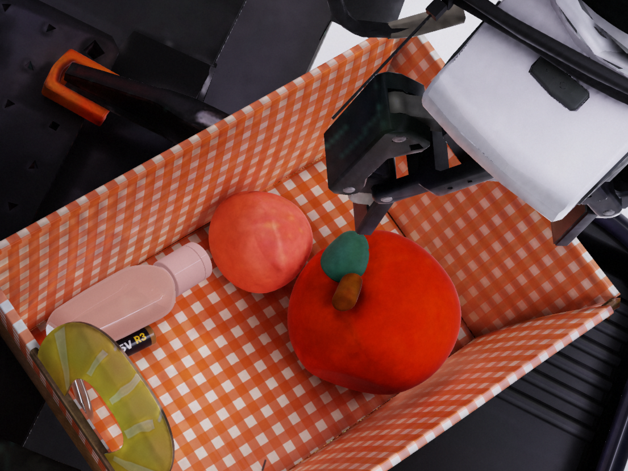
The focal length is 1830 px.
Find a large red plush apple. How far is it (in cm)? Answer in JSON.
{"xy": [386, 287], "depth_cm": 88.1}
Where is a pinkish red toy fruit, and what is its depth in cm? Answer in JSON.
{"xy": [274, 234], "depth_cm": 89.9}
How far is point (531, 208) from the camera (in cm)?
91.8
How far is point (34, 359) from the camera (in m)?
0.795
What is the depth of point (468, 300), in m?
0.965
